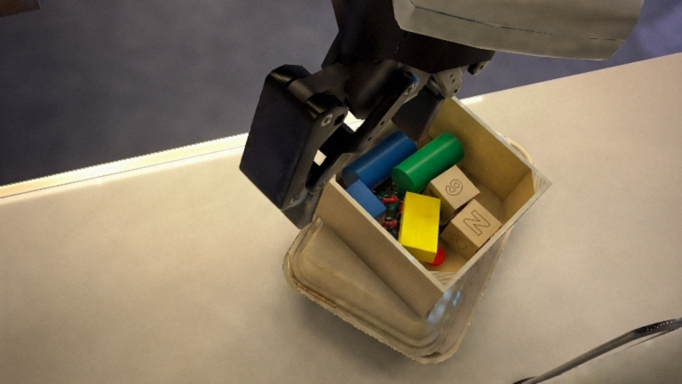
[request] What is the depth value of the yellow block at <417, 215>, in cm? A rough figure will do. Write numbers in words.
[reply] Fifty-two centimetres.
[request] The cube at <475, 218> — depth, in cm? A rough figure will do. Write numbers in words.
[reply] Fifty-three centimetres.
[request] How far is the green round wooden block at <414, 167> to the yellow block at <417, 215>, in cm? A rough figure will do. Write numbers in words.
[reply] Four centimetres.
[request] Tell which is farther away: the spot at pixel <622, 157> or the spot at pixel <101, 244>.
[reply] The spot at pixel <622, 157>.
[request] At what distance from the camera does the green round wooden block at <414, 167> appear, in cm? A rough figure will do. Write numbers in words.
[reply] Fifty-three centimetres.
[request] Which is at a greater distance from the camera, the spot at pixel <575, 130> or the spot at pixel <292, 195>?
[reply] The spot at pixel <575, 130>.
